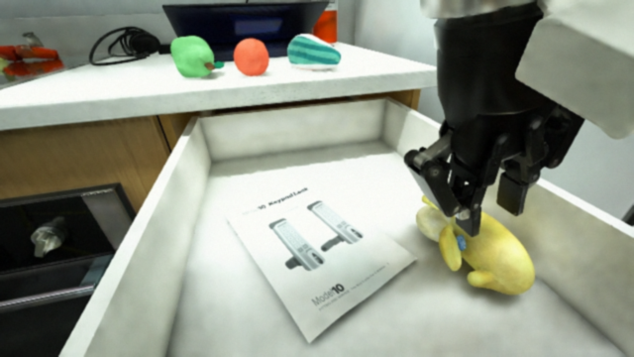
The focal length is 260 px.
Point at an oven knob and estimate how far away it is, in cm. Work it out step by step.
Position in the image: (43, 237)
Edge pixels: (38, 228), (52, 249)
Size in the image = sqrt((52 - 38)^2 + (249 - 228)^2) = 25 px
True size: about 3.9 cm
Depth = focal length * true size / size in the image = 260 * 3.9 / 25 = 40.6 cm
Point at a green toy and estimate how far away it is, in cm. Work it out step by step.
Position in the image: (192, 52)
Edge pixels: (175, 64), (209, 48)
Size in the image = sqrt((209 - 175)^2 + (64 - 48)^2) = 38 px
True size: about 6.0 cm
Depth = focal length * true size / size in the image = 260 * 6.0 / 38 = 41.1 cm
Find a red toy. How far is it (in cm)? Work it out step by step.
Position in the image: (247, 59)
Edge pixels: (233, 57), (269, 57)
Size in the image = 269 - 233 = 36 px
True size: about 5.3 cm
Depth = focal length * true size / size in the image = 260 * 5.3 / 36 = 38.3 cm
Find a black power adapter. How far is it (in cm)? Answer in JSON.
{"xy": [139, 43], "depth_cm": 70.0}
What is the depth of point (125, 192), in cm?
42.9
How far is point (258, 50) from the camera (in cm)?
38.9
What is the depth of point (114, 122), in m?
0.373
